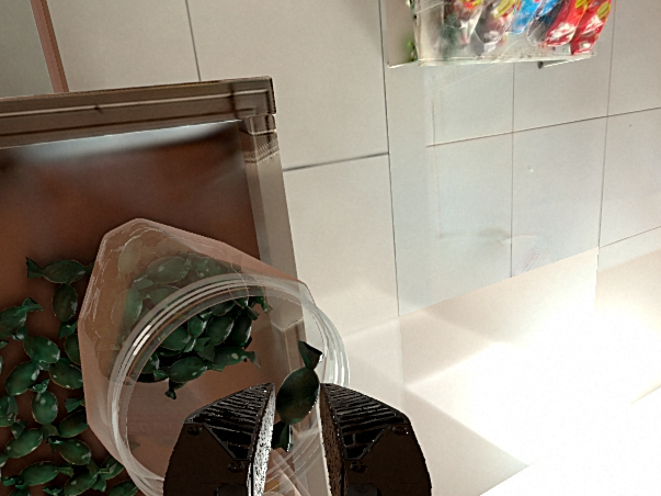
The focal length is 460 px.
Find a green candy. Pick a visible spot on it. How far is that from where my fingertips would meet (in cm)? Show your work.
Where the fingertips would meet: pixel (297, 392), depth ≈ 20.3 cm
Green candy: pixel (301, 386), depth ≈ 19.3 cm
Forward = object depth − fingertip depth = 19.3 − 20.3 = -1.0 cm
Right of the fingertips ≈ 0.2 cm
Down from the fingertips ≈ -0.5 cm
Distance = √(forward² + right² + down²) = √((-1.0)² + 0.2² + (-0.5)²) = 1.1 cm
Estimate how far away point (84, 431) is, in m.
0.370
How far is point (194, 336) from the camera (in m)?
0.312
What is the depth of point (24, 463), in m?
0.354
